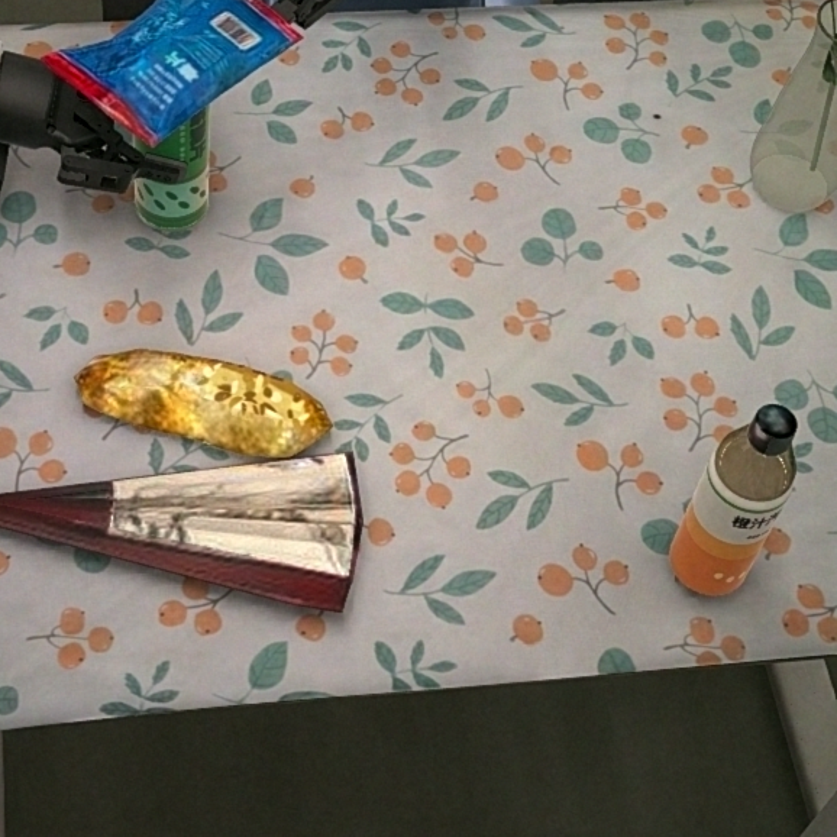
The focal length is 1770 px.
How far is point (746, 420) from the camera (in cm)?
150.2
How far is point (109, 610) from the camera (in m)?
1.346
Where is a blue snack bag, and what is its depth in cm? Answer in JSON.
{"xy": [142, 67], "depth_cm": 138.4}
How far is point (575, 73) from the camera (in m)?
1.722
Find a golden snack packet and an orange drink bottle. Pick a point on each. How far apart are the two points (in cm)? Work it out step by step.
Golden snack packet: pixel (171, 381), depth ≈ 143.9 cm
Orange drink bottle: pixel (745, 514), depth ≈ 128.6 cm
Offset in the image plane ≈ 44.6 cm
Depth offset = 143.9 − 128.6 = 15.3 cm
Straight-line distance = √(offset in the image plane² + depth offset²) = √(44.6² + 15.3²) = 47.2 cm
